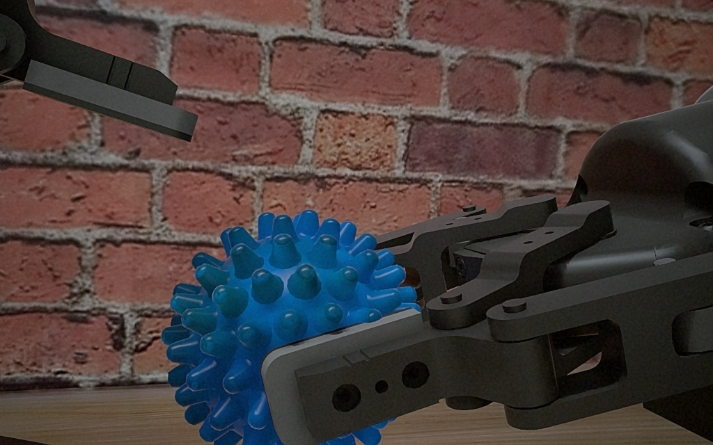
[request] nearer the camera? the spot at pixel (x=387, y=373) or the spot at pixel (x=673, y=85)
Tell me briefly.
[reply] The spot at pixel (x=387, y=373), I think.
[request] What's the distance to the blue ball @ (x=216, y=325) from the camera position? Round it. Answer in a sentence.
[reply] The camera is 7 in from the blue ball @ (x=216, y=325).
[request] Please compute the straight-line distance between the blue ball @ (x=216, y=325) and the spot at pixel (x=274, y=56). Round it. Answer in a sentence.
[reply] It comes to 23 in.
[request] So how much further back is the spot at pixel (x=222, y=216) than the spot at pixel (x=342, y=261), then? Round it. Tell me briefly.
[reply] About 21 in.
